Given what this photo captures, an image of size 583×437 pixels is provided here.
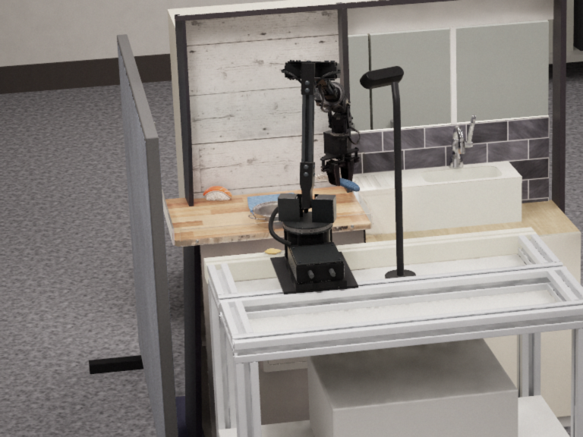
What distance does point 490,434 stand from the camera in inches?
138.30

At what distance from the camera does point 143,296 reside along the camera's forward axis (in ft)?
13.645

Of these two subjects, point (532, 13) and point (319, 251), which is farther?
point (532, 13)

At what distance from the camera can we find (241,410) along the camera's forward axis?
333.6 centimetres

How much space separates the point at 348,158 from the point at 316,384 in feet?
1.774

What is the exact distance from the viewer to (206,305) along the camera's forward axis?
12.709ft

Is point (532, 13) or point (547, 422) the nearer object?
point (547, 422)

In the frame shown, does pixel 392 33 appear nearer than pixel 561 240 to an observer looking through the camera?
No

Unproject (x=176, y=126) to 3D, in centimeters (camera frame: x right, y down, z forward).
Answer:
(-30.0, -24.1, 494.3)

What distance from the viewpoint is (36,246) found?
210.82 inches

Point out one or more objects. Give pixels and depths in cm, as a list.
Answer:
- toy salmon sushi [215, 192]: 401.0 cm

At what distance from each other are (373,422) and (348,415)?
51 mm

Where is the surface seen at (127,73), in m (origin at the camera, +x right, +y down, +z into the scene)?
(-0.348, -0.308, 4.011)

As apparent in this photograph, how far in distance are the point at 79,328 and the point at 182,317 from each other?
0.262 m

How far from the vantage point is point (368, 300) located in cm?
352.3

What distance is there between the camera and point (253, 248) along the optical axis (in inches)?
151.54

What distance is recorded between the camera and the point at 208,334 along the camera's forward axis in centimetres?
389.5

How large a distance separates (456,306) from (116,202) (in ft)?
7.673
